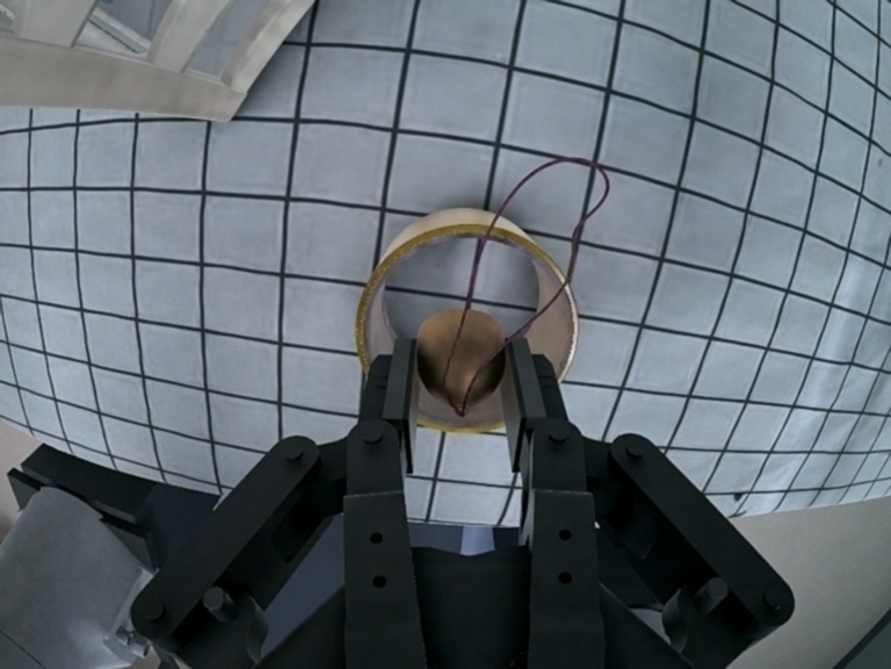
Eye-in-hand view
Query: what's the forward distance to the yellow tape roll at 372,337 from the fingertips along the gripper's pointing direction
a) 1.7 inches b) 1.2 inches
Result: a)
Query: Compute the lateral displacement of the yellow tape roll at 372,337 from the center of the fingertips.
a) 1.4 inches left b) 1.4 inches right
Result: a)
